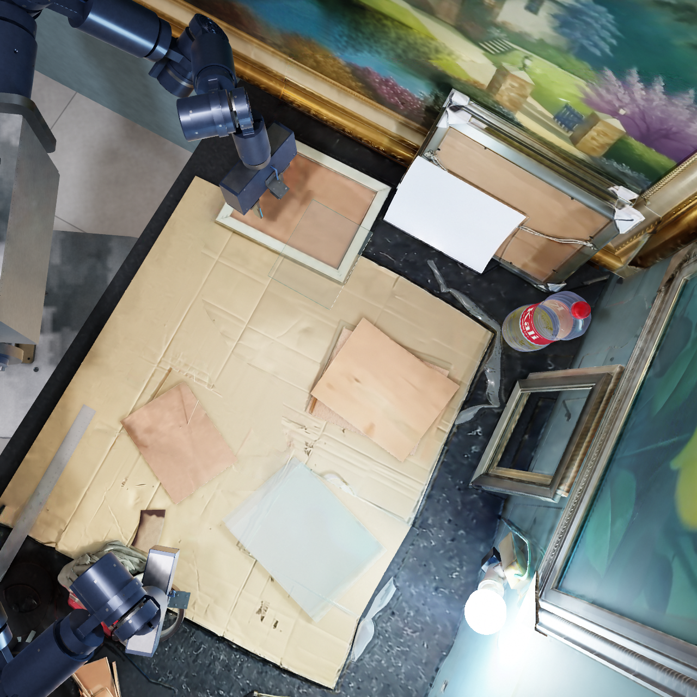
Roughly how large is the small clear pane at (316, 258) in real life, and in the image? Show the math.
Actual span ≈ 20.0 cm
Endpoints: (298, 292), (341, 215)
Apparent span = √((341 − 298)² + (292 − 215)²) = 88 px
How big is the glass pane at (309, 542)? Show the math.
Actual span ≈ 25.0 cm
Endpoints: (265, 496), (352, 586)
Apparent span = √((352 − 265)² + (586 − 496)²) = 125 px
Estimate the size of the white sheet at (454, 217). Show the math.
Actual span ≈ 24.9 cm
Endpoints: (399, 186), (501, 244)
Apparent span = √((501 − 399)² + (244 − 186)²) = 117 px
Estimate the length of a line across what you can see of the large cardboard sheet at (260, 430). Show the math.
Actual span ≈ 74.6 cm
Endpoints: (92, 345), (417, 510)
Apparent span = √((417 − 92)² + (510 − 345)²) = 364 px
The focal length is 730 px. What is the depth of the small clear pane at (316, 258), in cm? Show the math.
Distance from the camera = focal length × actual span ÷ apparent span = 730 × 20.0 ÷ 88 = 165.9 cm
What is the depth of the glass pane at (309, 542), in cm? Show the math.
Distance from the camera = focal length × actual span ÷ apparent span = 730 × 25.0 ÷ 125 = 146.0 cm
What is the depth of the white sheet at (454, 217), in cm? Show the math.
Distance from the camera = focal length × actual span ÷ apparent span = 730 × 24.9 ÷ 117 = 155.4 cm
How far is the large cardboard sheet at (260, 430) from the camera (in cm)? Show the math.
Distance from the camera = focal length × actual span ÷ apparent span = 730 × 74.6 ÷ 364 = 149.6 cm
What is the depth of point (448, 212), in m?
1.54
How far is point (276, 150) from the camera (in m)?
1.30
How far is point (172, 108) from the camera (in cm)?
214.3
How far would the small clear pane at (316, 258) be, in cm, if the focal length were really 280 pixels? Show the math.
Distance from the camera = focal length × actual span ÷ apparent span = 280 × 20.0 ÷ 88 = 63.6 cm
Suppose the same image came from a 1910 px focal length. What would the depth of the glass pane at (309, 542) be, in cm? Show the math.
Distance from the camera = focal length × actual span ÷ apparent span = 1910 × 25.0 ÷ 125 = 382.0 cm
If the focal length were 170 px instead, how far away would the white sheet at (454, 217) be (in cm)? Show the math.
Distance from the camera = focal length × actual span ÷ apparent span = 170 × 24.9 ÷ 117 = 36.2 cm
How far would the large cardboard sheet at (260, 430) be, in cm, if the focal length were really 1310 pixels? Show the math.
Distance from the camera = focal length × actual span ÷ apparent span = 1310 × 74.6 ÷ 364 = 268.5 cm
